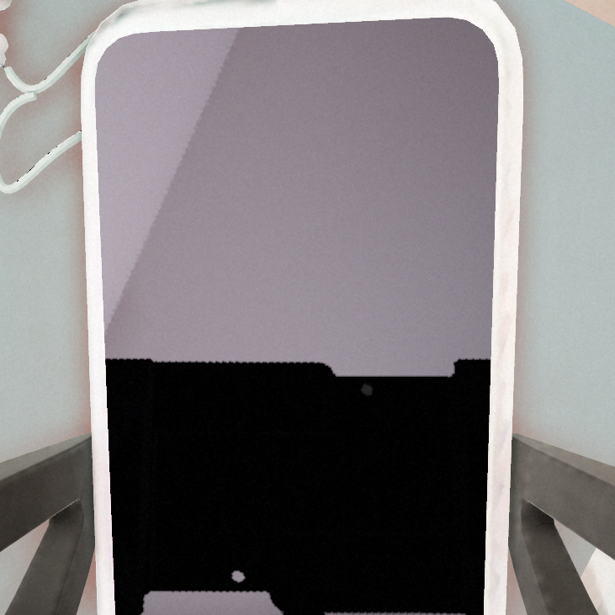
Query: Find out if the spot at (x=361, y=499) is farther than 72 mm from the camera
Result: yes
Query: Find the real distance, not the image one, between the spot at (x=21, y=479) and the spot at (x=263, y=305). Answer in millimeters. Number only.
Result: 49
Query: distance from camera to the spot at (x=124, y=513) in millimeters? Number only.
Result: 125
Query: Which is nearer to the camera, would you say: the spot at (x=21, y=479) or the spot at (x=323, y=167)?
Result: spot at (x=21, y=479)
Query: In this picture, how far from the camera is the spot at (x=204, y=601) in millimeters? Number only.
Result: 126
